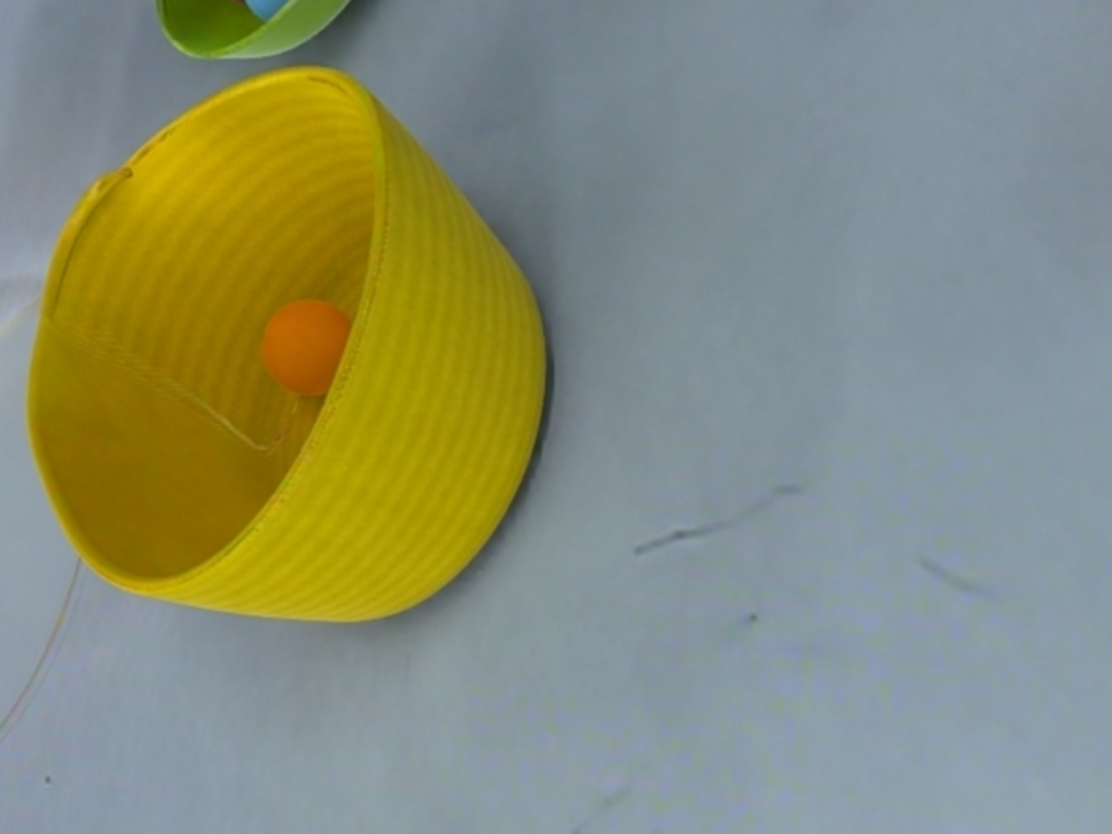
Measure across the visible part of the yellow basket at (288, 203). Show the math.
Real span ≈ 19.2 cm
Edge pixels: (67, 536), (483, 220)
Span in the image = sqrt((483 - 67)^2 + (536 - 220)^2) = 522 px
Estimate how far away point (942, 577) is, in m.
0.46
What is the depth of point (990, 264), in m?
0.47
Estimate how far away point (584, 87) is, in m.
0.62
